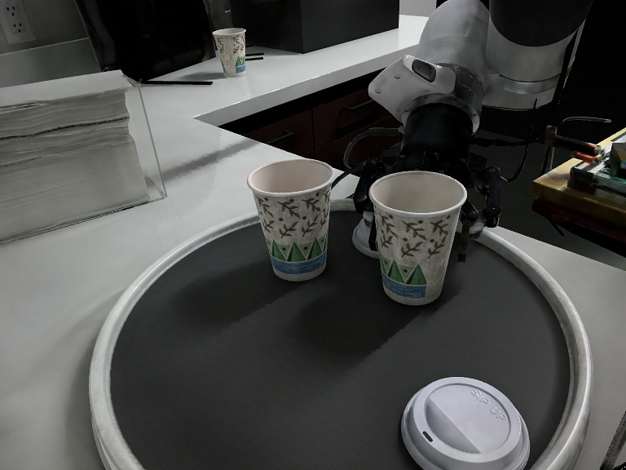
Checking: how far is the coffee cup at x=398, y=198 from my camera right now, in centimeters? 51.1 cm
Checking: how far is the paper cup at x=227, y=42 from my camera right now, in centimeters? 132.4 cm
Checking: how far is point x=134, y=35 from my camera right now, in centimeters? 134.4 cm
Checking: how far is the clear napkin holder at x=127, y=113 from my camera right now, in centimeters? 69.7 cm
